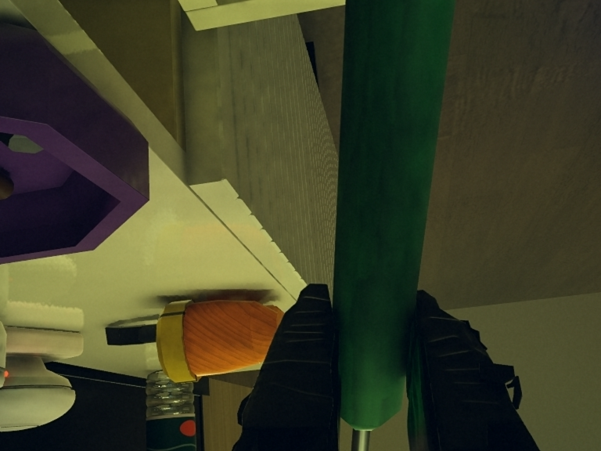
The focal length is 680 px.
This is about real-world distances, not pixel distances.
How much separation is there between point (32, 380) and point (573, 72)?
3.147 feet

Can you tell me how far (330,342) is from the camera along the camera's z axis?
0.307ft

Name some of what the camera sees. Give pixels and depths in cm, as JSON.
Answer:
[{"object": "orange smoking pipe", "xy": [217, 345], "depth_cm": 45.5}]

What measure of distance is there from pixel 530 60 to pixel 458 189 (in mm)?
581

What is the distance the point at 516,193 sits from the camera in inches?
66.22

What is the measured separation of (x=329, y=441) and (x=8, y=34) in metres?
0.13

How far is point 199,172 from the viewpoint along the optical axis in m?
0.28

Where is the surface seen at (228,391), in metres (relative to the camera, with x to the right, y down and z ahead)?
(-0.177, 0.411, 1.675)

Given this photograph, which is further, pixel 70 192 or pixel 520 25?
pixel 520 25

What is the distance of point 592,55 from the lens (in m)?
1.07

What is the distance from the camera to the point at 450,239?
204.2cm

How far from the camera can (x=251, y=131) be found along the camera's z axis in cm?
34.9

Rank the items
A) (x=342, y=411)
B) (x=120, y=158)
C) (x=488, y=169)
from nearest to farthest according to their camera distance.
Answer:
(x=342, y=411) → (x=120, y=158) → (x=488, y=169)

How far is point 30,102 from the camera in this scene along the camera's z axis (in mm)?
157

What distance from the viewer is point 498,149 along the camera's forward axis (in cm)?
140.5

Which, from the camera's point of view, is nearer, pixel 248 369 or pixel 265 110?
pixel 265 110

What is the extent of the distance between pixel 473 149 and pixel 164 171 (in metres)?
1.21

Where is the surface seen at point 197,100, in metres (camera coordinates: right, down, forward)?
(-0.044, -0.053, 0.290)
